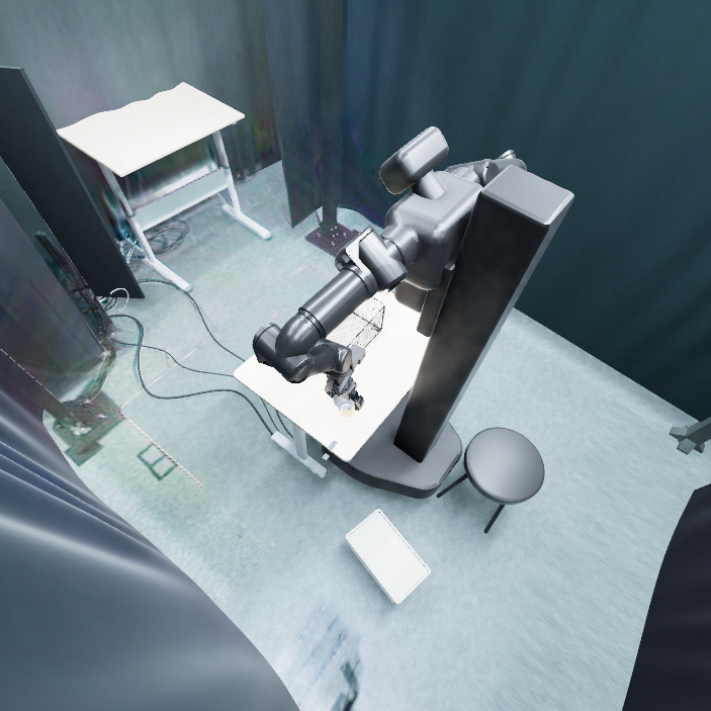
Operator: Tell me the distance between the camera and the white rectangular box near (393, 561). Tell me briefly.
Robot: About 1.698 meters from the camera.
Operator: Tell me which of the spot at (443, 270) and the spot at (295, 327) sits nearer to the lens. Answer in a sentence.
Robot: It's the spot at (295, 327).
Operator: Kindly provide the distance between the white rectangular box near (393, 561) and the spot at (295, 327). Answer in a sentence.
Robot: That's roughly 1.295 meters.
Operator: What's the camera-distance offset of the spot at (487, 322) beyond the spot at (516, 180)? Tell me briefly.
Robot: Approximately 0.168 meters.
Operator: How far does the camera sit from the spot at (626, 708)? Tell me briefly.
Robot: Roughly 1.536 meters.
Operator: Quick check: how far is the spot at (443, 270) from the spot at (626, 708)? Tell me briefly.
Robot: About 1.947 meters, straight-line.
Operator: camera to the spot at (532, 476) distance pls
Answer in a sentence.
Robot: I'd say 1.687 meters.
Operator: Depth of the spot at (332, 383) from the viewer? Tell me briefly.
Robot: Around 1.210 meters.
